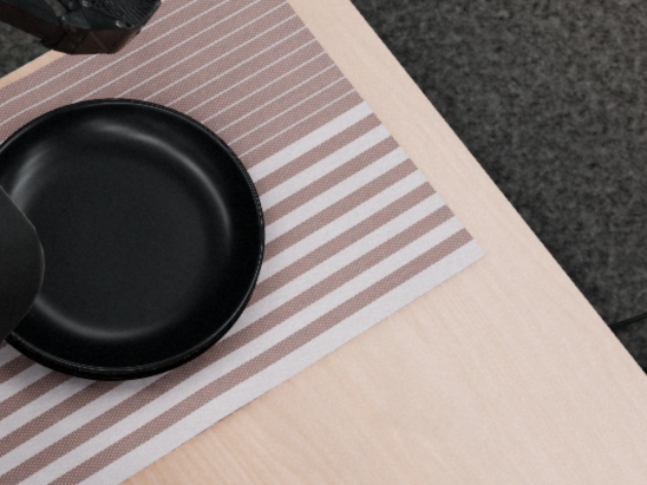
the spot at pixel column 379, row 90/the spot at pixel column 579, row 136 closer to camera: spot at pixel column 379, row 90
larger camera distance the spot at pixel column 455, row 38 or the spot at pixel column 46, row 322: spot at pixel column 455, row 38
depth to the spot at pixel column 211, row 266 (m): 1.63
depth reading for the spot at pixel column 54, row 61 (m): 1.72
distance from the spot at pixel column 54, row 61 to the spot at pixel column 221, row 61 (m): 0.12
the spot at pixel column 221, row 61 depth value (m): 1.73
